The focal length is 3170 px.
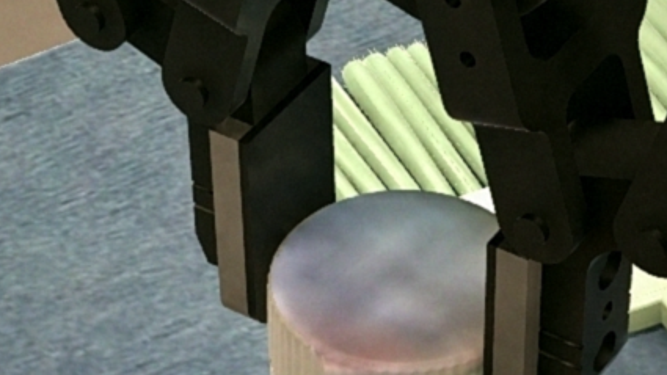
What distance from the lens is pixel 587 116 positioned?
1.437 ft

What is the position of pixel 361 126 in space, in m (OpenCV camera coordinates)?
(0.007, -0.015, 0.788)

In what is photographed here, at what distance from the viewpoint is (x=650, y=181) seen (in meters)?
0.411

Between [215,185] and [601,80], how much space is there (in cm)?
6.3

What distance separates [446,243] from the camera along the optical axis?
1.548ft

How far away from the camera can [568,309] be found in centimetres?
44.2

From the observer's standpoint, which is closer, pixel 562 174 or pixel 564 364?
pixel 562 174

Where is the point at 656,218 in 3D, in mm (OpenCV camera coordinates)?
(42, 4, 414)

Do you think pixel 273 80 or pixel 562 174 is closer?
pixel 562 174

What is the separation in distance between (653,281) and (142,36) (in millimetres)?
308

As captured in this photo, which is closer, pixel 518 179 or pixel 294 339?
pixel 518 179

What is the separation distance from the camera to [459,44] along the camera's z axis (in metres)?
0.409

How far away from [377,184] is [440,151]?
0.020 metres

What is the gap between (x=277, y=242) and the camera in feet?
1.553

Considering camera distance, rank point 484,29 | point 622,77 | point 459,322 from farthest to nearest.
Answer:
point 459,322, point 622,77, point 484,29

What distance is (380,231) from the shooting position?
0.474 meters

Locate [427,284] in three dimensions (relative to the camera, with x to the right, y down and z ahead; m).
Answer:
(0.014, 0.014, 0.465)

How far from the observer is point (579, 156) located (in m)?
0.429

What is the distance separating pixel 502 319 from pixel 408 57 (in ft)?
1.209

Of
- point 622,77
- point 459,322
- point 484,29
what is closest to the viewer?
point 484,29

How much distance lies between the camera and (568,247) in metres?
0.427

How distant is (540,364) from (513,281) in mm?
18
